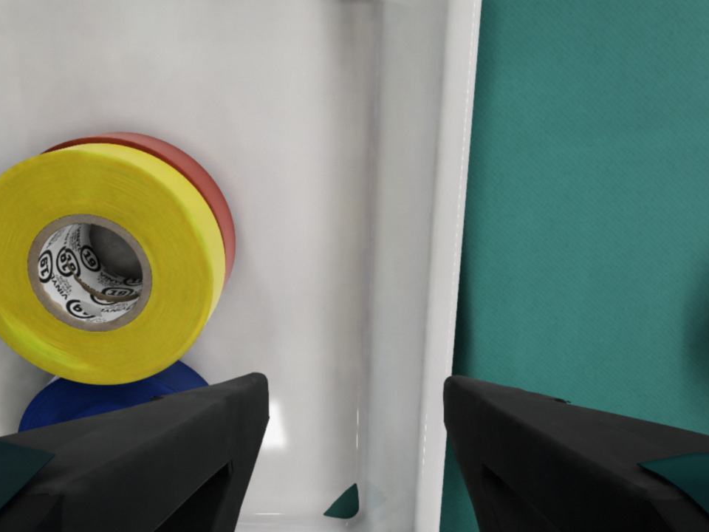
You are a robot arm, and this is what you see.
I need to know: is the orange red tape roll @ x=133, y=142 nearer the camera than the spot at x=338, y=342 is?
A: No B: Yes
B
I need to know: is the spot at x=455, y=35 nearer the camera than the spot at x=196, y=495 is?
A: Yes B: No
B
I need to know: is the spot at x=536, y=286 nearer the camera than the spot at x=80, y=202 is?
A: No B: Yes
A
please estimate depth for the yellow tape roll @ x=23, y=233
A: 17.9 cm B: 12.1 cm
A
please estimate depth for the spot at x=179, y=193
A: 17.8 cm B: 10.3 cm
A
